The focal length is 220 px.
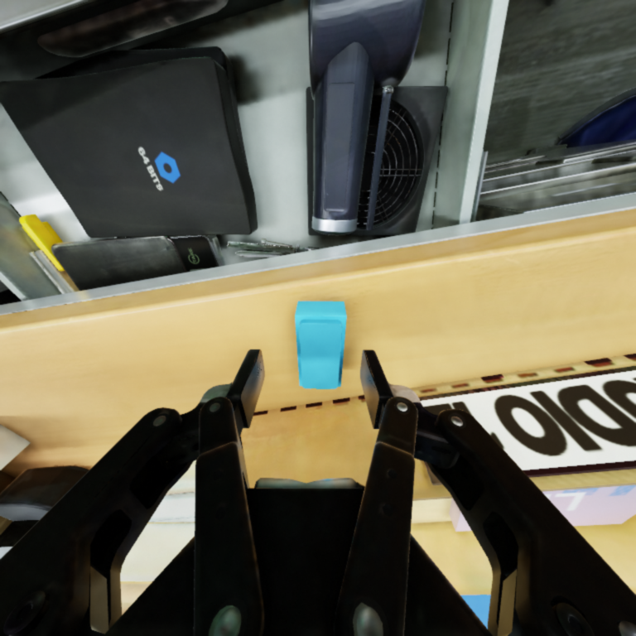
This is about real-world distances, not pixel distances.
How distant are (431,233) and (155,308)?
0.727ft

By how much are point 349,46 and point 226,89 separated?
4.09 inches

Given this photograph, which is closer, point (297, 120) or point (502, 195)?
point (297, 120)

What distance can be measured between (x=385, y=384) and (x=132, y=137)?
294 millimetres

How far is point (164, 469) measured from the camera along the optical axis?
3.44 inches

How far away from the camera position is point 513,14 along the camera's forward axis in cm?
67.9

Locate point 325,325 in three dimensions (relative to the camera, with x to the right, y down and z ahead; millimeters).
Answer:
(4, 5, 131)

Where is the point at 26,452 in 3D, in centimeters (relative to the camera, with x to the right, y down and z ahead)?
(-36.6, 16.9, 27.3)

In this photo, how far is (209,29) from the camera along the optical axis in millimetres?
184

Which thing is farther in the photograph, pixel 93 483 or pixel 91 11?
pixel 91 11

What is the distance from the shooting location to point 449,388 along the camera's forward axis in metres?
0.183

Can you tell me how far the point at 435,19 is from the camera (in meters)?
0.179

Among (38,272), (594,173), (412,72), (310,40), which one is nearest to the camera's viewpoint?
(310,40)

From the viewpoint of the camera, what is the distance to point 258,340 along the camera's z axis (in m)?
0.169

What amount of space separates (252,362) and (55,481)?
14.76 inches

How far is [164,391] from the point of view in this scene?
20.4 cm

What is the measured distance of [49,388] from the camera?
206 millimetres
